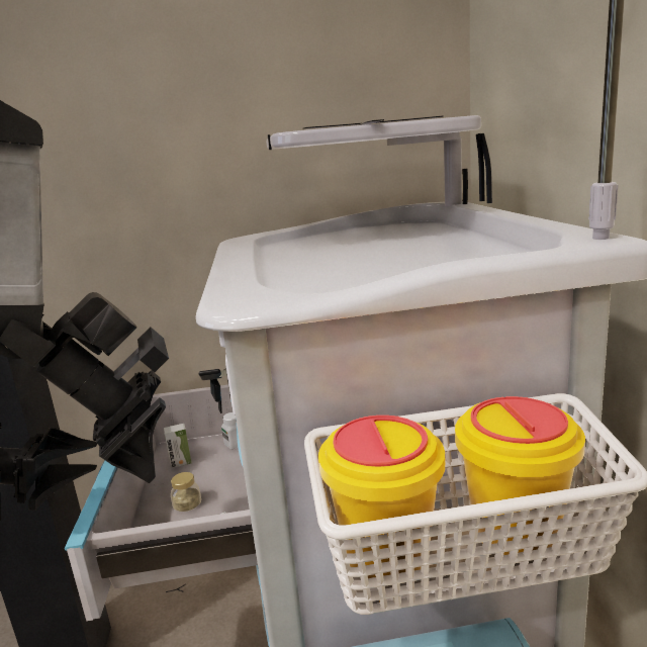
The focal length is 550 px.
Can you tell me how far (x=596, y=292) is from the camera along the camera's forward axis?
0.631 m

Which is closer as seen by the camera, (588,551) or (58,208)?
(588,551)

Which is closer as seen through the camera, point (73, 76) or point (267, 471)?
point (267, 471)

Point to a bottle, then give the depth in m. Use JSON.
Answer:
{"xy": [184, 500], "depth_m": 0.895}

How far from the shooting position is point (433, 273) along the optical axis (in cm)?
57.8

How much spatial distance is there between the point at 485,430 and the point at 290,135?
0.548 metres

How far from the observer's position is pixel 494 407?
0.592 meters

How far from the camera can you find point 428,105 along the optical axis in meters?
1.287

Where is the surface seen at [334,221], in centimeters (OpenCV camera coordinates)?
(2.2, -21.5, 116.4)

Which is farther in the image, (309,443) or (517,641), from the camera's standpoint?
(517,641)

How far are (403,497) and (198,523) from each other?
0.338m

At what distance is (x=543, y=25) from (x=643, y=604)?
100.0 centimetres

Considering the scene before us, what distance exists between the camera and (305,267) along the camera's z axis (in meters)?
0.827

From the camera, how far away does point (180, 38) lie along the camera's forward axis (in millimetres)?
1188

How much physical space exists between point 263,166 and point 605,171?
829 mm

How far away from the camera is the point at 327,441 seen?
55.8 centimetres

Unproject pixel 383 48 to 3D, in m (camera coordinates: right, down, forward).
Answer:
(0.136, -0.622, 1.240)

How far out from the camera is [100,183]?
125.5 cm
